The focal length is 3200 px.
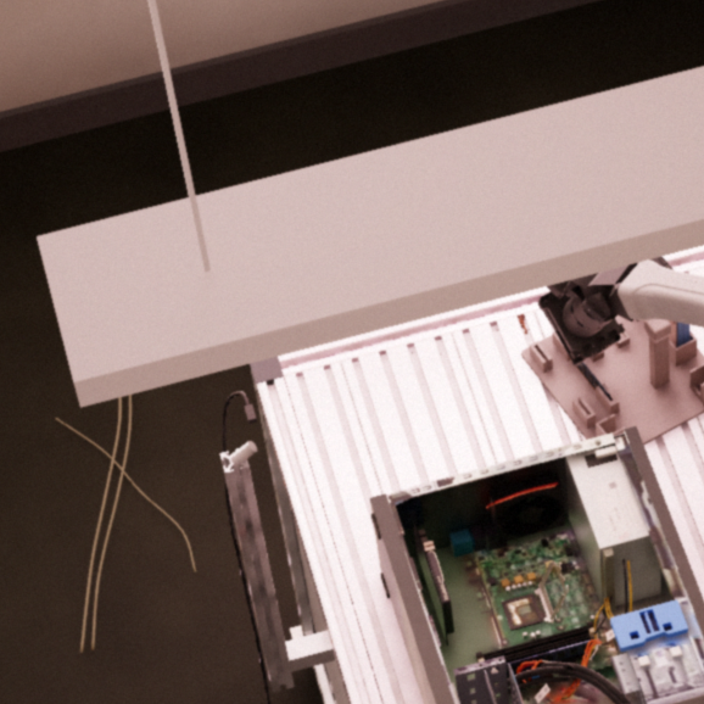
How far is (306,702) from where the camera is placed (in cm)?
507.5

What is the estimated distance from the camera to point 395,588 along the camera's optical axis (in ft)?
13.418

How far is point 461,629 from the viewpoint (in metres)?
4.164

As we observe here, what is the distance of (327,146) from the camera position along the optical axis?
571.3cm

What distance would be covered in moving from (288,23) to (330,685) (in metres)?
1.344

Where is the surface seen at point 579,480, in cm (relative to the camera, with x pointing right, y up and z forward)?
(29.2, -16.5, 411.6)

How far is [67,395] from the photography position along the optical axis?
5.451 metres

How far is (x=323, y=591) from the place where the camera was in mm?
4240

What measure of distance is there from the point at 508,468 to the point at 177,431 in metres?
1.364

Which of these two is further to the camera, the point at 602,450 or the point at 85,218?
the point at 85,218

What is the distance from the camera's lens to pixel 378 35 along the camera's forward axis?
577.6 cm

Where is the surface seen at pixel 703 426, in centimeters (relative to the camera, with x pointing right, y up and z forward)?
(47.7, -10.2, 434.0)

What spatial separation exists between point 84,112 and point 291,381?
143.3 centimetres

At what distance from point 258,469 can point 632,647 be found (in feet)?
4.851

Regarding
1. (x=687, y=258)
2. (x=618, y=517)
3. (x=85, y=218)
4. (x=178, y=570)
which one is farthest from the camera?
(x=85, y=218)

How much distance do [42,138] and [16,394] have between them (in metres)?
0.549

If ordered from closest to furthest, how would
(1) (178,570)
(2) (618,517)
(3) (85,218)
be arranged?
(2) (618,517), (1) (178,570), (3) (85,218)

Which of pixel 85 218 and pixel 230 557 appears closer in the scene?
pixel 230 557

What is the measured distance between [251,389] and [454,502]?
1.309 m

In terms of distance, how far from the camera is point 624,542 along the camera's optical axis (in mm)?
4055

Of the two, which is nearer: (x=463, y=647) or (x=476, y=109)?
(x=463, y=647)

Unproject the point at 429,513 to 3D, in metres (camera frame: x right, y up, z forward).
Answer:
(0.101, -0.210, 4.165)

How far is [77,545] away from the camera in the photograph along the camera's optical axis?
207.80 inches
